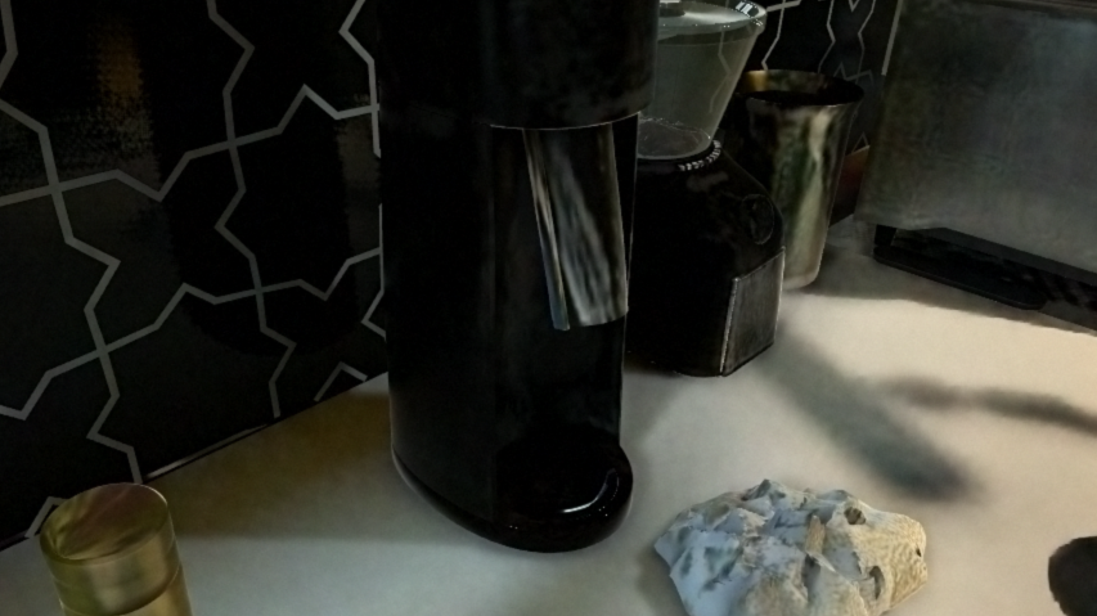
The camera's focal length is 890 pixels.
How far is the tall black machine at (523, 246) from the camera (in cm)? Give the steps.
Real size ≈ 14.4 cm
Edges: (381, 246), (631, 246)
Size in pixels = 631 − 381 = 250 px
Distance from the camera = focal length × real size / size in pixels = 890 × 14.4 / 250 = 51.3 cm
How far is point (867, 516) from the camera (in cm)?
52.3
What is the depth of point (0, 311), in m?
0.49
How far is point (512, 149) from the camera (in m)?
0.50
